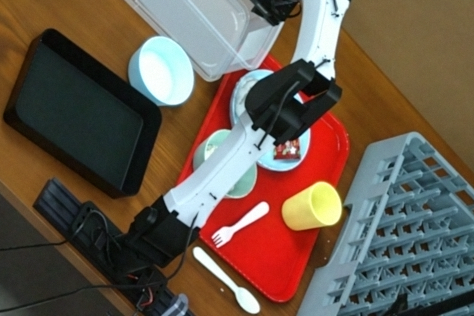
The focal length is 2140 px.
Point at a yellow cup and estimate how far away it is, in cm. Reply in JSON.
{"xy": [313, 212], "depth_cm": 368.7}
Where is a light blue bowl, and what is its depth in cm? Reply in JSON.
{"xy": [159, 57], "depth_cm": 365.6}
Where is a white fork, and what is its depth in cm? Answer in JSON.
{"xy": [263, 207], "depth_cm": 371.9}
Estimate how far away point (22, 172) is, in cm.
338.6
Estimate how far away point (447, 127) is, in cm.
409.8
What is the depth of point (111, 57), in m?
3.589
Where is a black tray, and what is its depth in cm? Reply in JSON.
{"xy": [114, 145], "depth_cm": 353.2}
